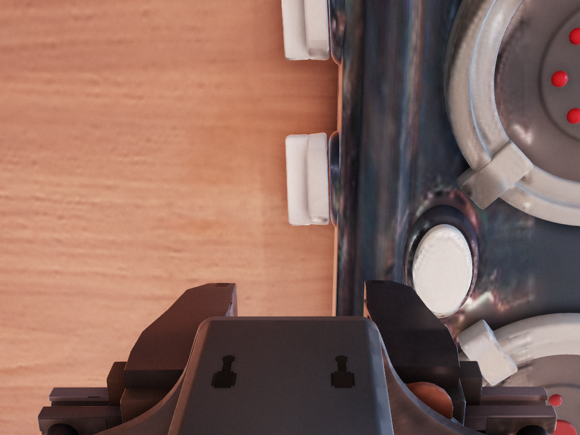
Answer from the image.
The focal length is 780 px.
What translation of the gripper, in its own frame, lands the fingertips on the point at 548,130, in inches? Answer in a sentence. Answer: It's 2.5in right, 1.6in up and 0.8in forward.
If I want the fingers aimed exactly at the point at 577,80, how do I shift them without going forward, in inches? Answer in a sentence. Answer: You'd go 2.7in right and 2.1in up.
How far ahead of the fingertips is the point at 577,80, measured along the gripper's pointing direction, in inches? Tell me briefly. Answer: About 0.8in along the axis.
